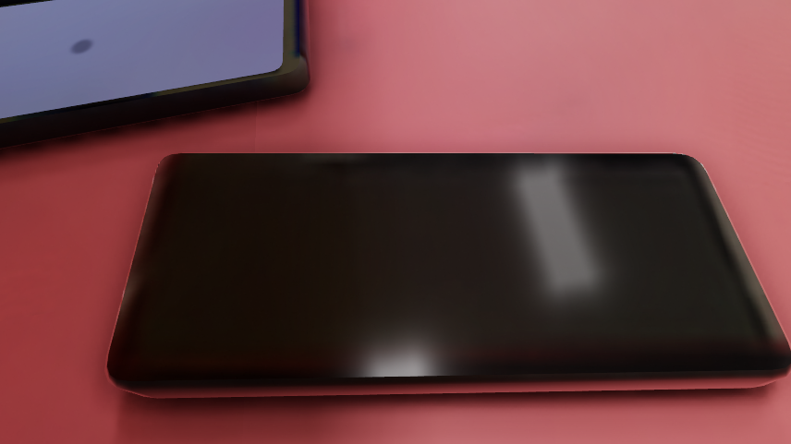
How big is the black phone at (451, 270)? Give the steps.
Real size: about 16.0 cm
Edges: (127, 276), (752, 265)
Size in pixels = sqrt((752 - 127)^2 + (276 - 265)^2) = 625 px
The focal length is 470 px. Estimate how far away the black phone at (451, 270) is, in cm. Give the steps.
Depth = focal length * real size / size in pixels = 470 * 16.0 / 625 = 12.0 cm
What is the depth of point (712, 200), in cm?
13.0
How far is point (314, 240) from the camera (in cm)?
12.6
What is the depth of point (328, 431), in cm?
11.6
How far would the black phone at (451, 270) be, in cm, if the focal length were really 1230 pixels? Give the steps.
Depth = focal length * real size / size in pixels = 1230 * 16.0 / 625 = 31.5 cm
